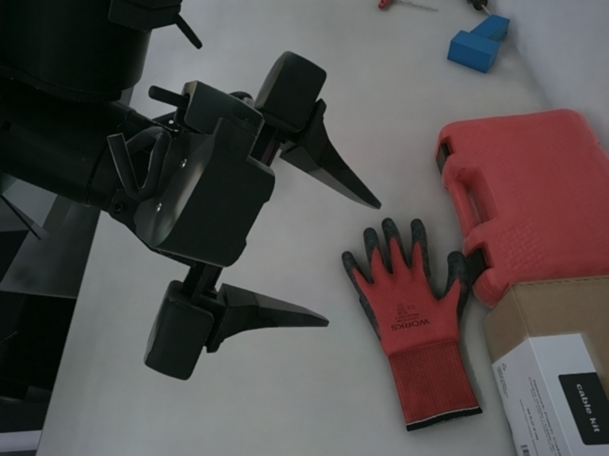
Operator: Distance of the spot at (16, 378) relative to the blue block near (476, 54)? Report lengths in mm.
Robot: 1056
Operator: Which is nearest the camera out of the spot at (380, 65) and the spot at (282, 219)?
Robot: spot at (282, 219)
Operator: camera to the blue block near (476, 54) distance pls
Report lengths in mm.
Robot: 710
